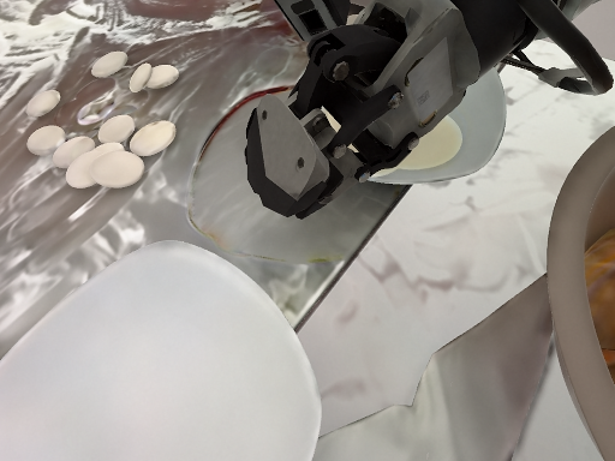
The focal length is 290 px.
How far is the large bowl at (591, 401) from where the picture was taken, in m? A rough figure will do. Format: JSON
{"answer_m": 0.10}

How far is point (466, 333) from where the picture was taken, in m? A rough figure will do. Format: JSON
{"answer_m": 0.18}

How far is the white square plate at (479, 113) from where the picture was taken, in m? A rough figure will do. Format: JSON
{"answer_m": 0.25}

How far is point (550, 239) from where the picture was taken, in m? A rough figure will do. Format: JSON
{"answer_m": 0.13}

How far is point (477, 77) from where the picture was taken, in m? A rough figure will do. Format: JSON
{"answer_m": 0.14}

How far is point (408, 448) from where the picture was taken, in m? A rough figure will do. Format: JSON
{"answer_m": 0.16}

